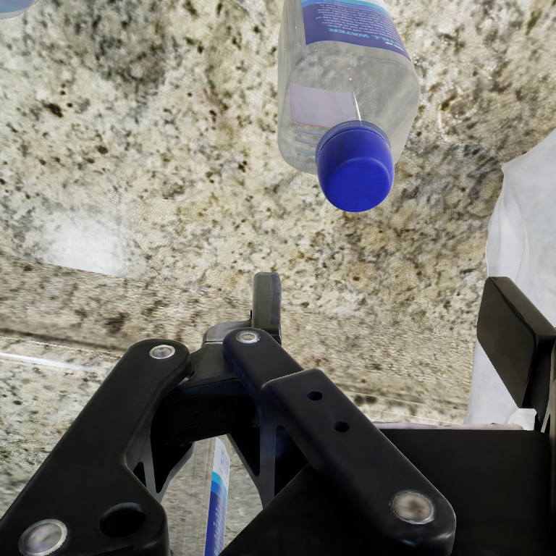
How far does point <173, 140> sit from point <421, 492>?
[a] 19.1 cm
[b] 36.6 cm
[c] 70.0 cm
b
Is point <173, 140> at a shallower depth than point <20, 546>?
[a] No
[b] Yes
a
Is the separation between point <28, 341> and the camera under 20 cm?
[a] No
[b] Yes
a
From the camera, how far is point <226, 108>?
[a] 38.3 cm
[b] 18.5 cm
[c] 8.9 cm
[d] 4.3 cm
a
